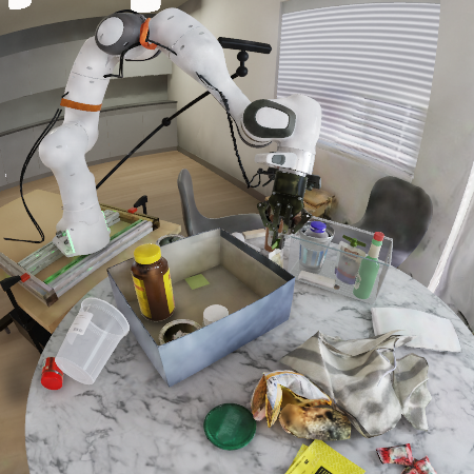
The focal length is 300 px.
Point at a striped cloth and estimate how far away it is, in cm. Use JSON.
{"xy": [382, 402], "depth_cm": 44.1}
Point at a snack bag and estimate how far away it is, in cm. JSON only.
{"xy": [295, 384], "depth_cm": 45.2}
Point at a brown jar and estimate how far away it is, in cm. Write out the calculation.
Pixel: (150, 288)
Opposite edges: (135, 293), (171, 286)
Span in pixels = sqrt((171 - 135)^2 + (293 - 286)^2) = 37 px
Physical span ≈ 7.8 cm
Distance = focal length * physical span / span in pixels = 300 * 7.8 / 37 = 63.2 cm
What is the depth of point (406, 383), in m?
0.487
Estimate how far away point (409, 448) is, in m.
0.408
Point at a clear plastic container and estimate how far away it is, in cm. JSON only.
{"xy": [76, 351], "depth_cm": 45.1}
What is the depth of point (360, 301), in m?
0.734
